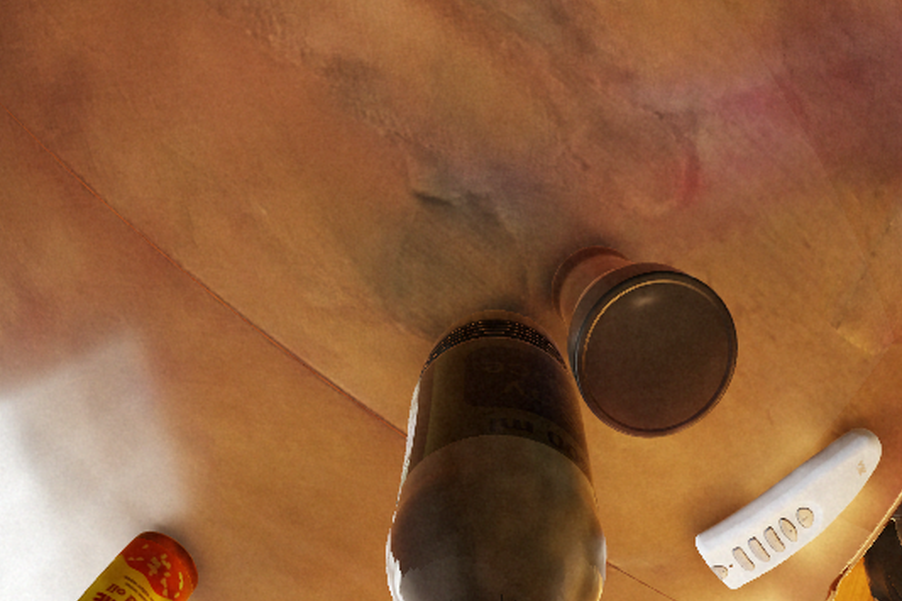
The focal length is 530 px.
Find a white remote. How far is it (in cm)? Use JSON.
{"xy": [799, 512], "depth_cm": 26.7}
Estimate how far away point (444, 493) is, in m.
0.113
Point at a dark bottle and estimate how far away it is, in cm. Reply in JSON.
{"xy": [456, 540], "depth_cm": 10.1}
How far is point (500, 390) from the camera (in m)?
0.159
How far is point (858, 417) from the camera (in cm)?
28.0
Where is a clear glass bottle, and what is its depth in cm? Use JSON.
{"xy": [165, 569], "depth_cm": 27.1}
